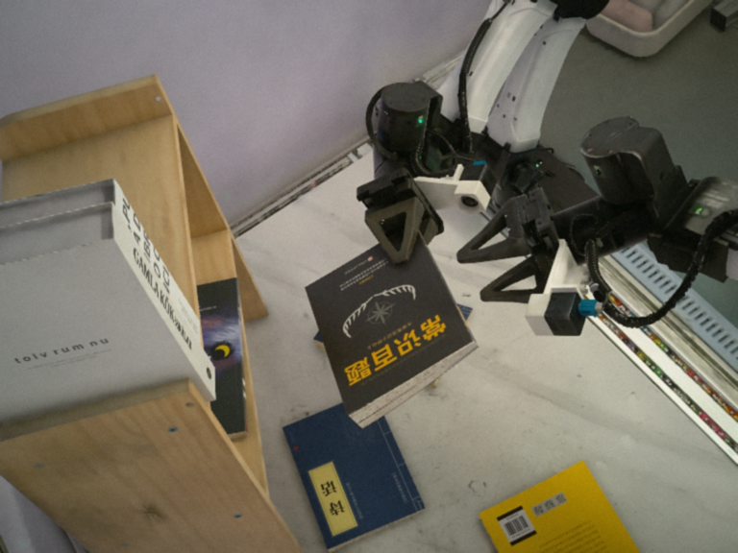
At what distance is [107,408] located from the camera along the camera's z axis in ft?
2.921

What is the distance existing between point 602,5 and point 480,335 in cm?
45.7

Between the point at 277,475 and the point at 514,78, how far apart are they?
59.9 cm

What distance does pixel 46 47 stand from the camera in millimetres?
1251

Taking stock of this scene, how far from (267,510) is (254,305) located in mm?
416

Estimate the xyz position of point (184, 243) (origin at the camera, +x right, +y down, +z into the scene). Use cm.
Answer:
(-18.5, -3.3, 104.1)

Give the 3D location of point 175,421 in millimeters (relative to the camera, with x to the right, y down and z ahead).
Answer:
(-172, 129, 923)

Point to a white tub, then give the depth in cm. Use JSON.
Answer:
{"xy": [609, 35], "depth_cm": 163.7}

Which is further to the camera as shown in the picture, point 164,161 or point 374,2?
point 374,2

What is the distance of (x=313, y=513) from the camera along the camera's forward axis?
131.4 centimetres

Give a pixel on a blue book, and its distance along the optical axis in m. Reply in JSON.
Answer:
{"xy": [341, 491], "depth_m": 1.313}

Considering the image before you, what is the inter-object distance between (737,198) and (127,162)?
0.622 m

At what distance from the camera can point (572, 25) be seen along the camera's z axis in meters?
1.269

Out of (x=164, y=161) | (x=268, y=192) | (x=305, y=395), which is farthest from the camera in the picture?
(x=268, y=192)

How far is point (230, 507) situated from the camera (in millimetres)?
1086

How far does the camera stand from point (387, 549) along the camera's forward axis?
1271 mm

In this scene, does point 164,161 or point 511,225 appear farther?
point 164,161

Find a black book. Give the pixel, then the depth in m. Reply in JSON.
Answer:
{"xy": [395, 331], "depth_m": 1.068}

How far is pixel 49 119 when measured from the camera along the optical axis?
1117 mm

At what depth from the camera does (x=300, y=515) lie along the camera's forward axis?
4.318ft
